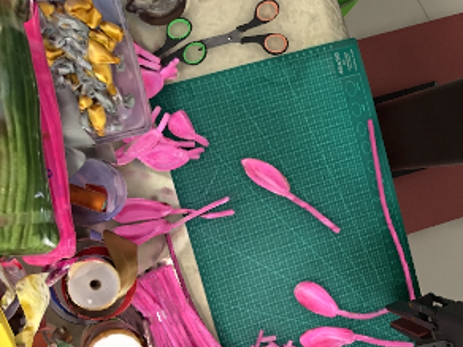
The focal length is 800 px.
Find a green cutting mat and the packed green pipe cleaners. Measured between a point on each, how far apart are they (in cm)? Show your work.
Green cutting mat: at (259, 262), depth ≈ 108.5 cm
Packed green pipe cleaners: at (18, 110), depth ≈ 82.3 cm
Offset across the image ≈ 30.6 cm
Depth offset = 108.5 - 82.3 = 26.2 cm
Straight-line distance = √(offset across the image² + depth offset²) = √(30.6² + 26.2²) = 40.3 cm
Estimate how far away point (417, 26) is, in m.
1.868
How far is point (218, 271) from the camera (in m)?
1.074
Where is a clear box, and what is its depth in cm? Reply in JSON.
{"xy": [99, 5], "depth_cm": 95.3}
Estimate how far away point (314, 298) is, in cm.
109.5
